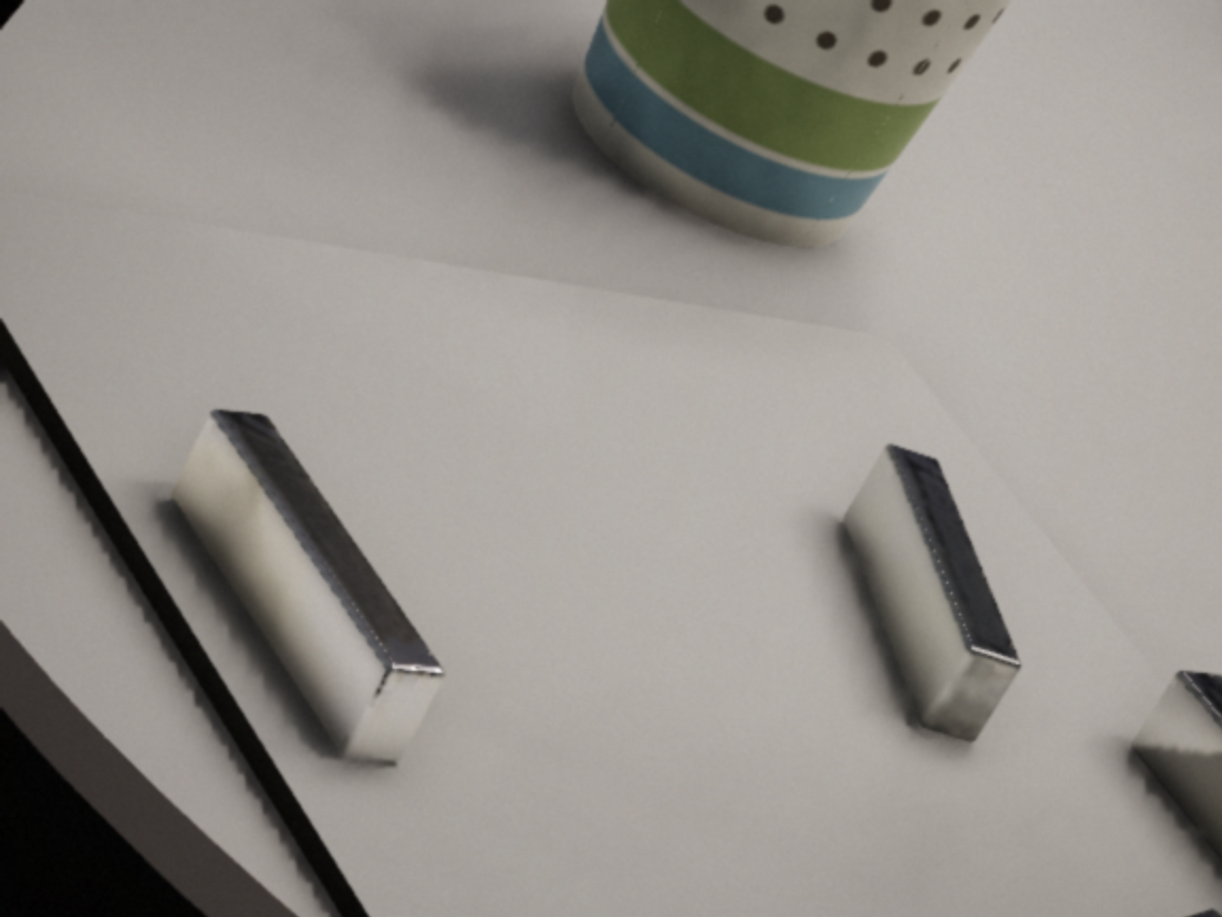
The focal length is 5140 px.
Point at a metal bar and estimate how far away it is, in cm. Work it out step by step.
Position in the image: (255, 535)
Edge pixels: (254, 619), (360, 548)
Span in the image = √((360 − 254)² + (619 − 548)²) = 128 px
Physical span ≈ 1.9 cm
Distance = focal length × physical span / span in the image = 5140 × 1.9 / 128 = 76.3 cm
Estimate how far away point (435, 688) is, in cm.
72.6
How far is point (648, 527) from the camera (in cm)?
82.8
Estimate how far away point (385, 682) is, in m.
0.720
